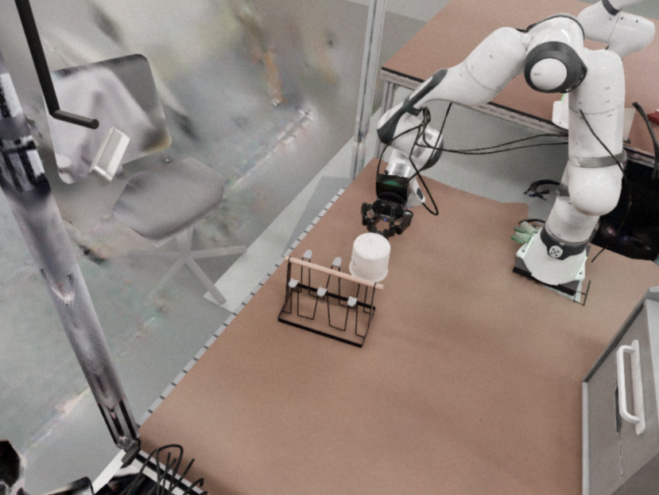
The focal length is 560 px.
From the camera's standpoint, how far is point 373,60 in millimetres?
1806

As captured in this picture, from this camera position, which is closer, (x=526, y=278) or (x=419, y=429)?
(x=419, y=429)

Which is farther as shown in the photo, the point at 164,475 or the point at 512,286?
the point at 512,286

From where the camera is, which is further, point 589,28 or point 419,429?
point 589,28

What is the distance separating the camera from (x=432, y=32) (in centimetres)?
267.3

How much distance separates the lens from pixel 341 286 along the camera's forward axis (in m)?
1.544

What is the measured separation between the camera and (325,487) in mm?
1163

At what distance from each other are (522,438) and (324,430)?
1.450ft

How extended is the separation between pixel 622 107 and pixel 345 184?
1869 mm

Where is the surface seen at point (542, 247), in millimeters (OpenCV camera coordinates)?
(573, -1, 1533)

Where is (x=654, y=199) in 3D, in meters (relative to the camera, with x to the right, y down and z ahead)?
(1.314, -0.194, 2.322)

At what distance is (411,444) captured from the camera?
1.241 m

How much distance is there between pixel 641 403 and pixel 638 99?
1.715 metres

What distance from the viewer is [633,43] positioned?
1.957 metres

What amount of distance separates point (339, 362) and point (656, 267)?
0.996 metres

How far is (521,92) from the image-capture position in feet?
7.631

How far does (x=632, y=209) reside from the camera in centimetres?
239.5
